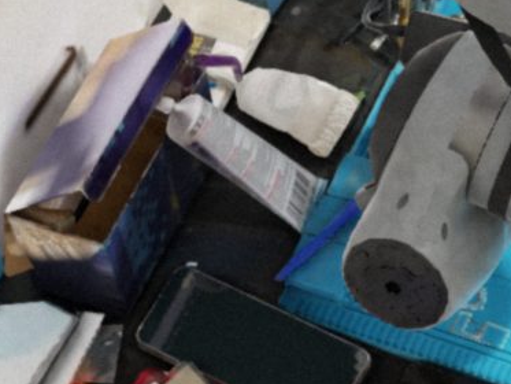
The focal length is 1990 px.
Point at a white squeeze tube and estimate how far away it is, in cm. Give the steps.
Position in the image: (289, 104)
Edges: (248, 72), (343, 130)
Apparent size = sqrt((343 - 248)^2 + (130 - 72)^2) = 111 px
Real size ≈ 8.7 cm
Depth = focal length * real size / apparent size = 1990 * 8.7 / 111 = 156.0 cm
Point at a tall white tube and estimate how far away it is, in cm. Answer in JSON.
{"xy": [265, 181], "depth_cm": 146.5}
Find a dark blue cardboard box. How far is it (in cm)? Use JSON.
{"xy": [95, 280], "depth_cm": 144.5}
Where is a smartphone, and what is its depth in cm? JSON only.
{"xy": [239, 353], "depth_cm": 142.5}
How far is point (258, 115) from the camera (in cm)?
154.9
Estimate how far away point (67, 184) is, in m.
1.379
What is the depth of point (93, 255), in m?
1.416
